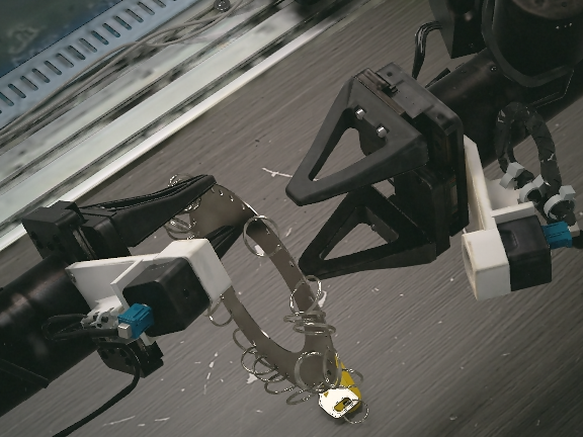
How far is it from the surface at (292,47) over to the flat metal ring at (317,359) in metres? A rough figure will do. 0.4 metres
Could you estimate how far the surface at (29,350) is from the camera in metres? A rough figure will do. 1.2 metres
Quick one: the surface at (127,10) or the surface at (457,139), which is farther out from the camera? the surface at (127,10)
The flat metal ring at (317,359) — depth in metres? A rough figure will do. 1.2 metres
